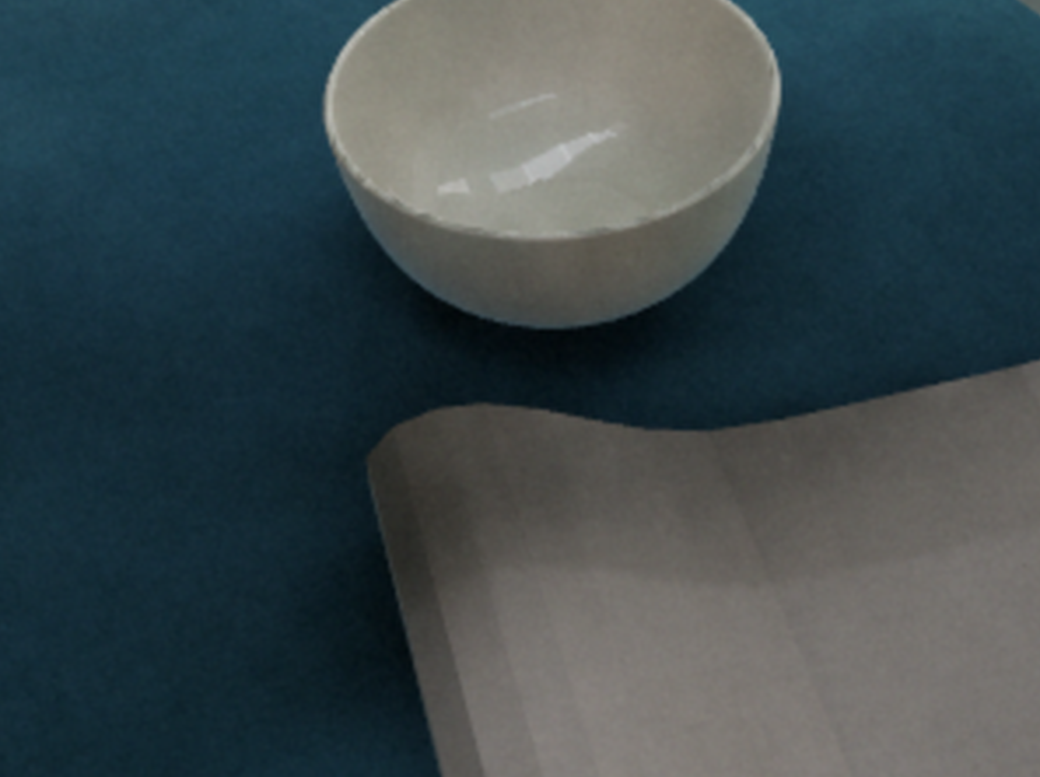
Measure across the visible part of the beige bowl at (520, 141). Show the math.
True size: about 11.3 cm
Edge pixels: (329, 141), (769, 141)
Size in the image = 769 - 329 = 440 px
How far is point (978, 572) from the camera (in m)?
0.463
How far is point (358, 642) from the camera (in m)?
0.464
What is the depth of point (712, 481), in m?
0.481
